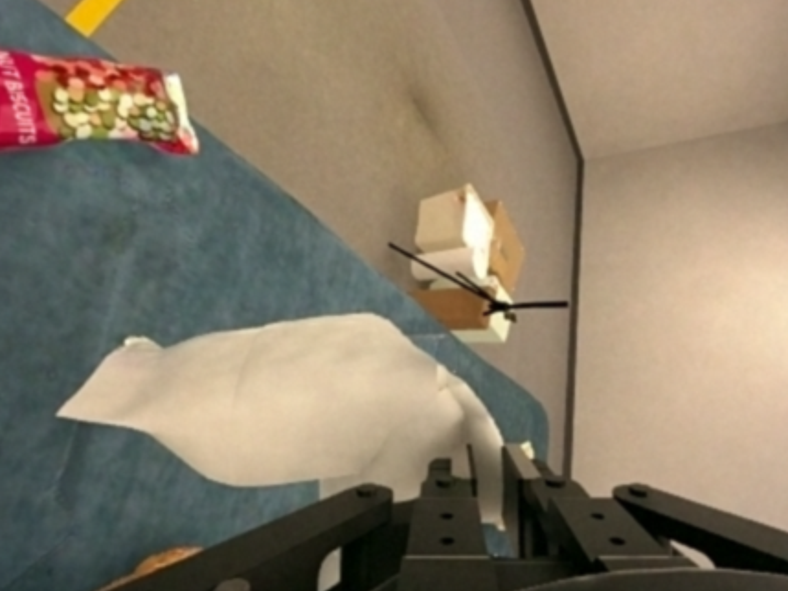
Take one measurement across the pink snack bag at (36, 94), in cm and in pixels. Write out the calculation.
Actual size ≈ 6.1 cm
Edges: (31, 148), (40, 55)
Apparent size = sqrt((40 - 31)^2 + (148 - 55)^2) = 93 px
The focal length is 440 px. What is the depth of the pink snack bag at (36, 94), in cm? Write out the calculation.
Distance from the camera = focal length * actual size / apparent size = 440 * 6.1 / 93 = 28.9 cm
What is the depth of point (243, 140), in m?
1.334
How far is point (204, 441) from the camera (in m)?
0.136
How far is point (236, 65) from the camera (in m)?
1.331
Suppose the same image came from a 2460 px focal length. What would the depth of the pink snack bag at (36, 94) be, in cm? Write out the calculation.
Distance from the camera = focal length * actual size / apparent size = 2460 * 6.1 / 93 = 161.4 cm
